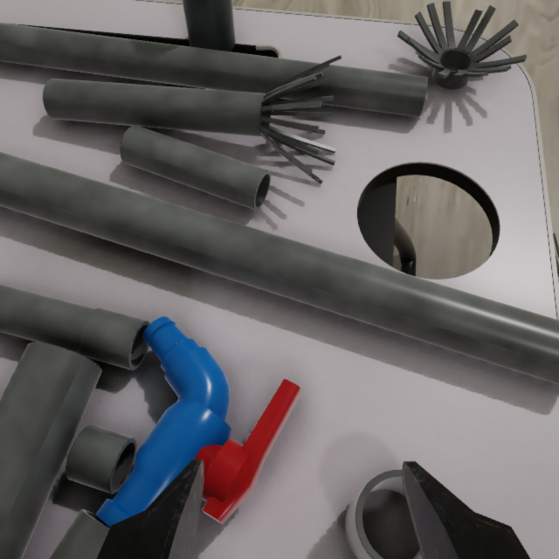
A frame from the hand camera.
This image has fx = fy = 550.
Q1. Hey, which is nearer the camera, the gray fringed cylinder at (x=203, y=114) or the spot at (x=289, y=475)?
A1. the spot at (x=289, y=475)

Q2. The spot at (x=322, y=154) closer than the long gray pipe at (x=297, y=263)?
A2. no

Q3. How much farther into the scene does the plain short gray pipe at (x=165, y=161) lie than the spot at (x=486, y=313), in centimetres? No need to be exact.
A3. 5 cm

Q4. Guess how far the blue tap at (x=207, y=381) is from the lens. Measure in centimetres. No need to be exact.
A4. 22 cm

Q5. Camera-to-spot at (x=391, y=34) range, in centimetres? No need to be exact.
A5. 35 cm

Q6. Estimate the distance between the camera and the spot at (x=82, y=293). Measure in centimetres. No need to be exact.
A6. 26 cm

